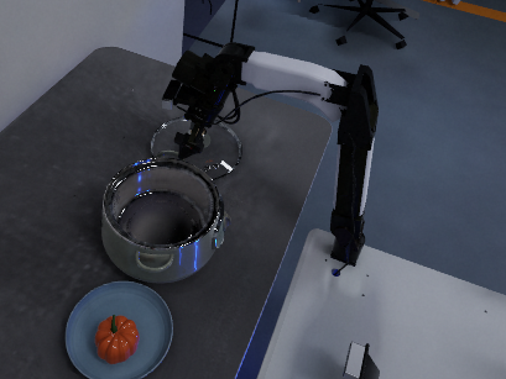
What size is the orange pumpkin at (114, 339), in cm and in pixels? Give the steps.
Physical size: about 7.8 cm
Edge pixels: (95, 339), (139, 339)
Size in the image = 139 - 95 = 44 px
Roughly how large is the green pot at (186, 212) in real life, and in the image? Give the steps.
Physical size: about 25.6 cm
Edge pixels: (104, 248), (218, 191)
Size in the image = sqrt((218 - 104)^2 + (248 - 191)^2) = 127 px
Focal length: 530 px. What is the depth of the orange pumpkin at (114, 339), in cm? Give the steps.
Depth = focal length * physical size / size in the image = 530 * 7.8 / 44 = 94.0 cm
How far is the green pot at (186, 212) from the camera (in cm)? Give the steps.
Depth = focal length * physical size / size in the image = 530 * 25.6 / 127 = 106.8 cm
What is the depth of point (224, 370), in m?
0.957
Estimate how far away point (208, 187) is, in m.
1.113
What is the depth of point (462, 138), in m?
2.631
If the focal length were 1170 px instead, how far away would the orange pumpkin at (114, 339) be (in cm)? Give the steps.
Depth = focal length * physical size / size in the image = 1170 * 7.8 / 44 = 207.4 cm
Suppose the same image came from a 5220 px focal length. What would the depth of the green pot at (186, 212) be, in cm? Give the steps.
Depth = focal length * physical size / size in the image = 5220 * 25.6 / 127 = 1052.2 cm
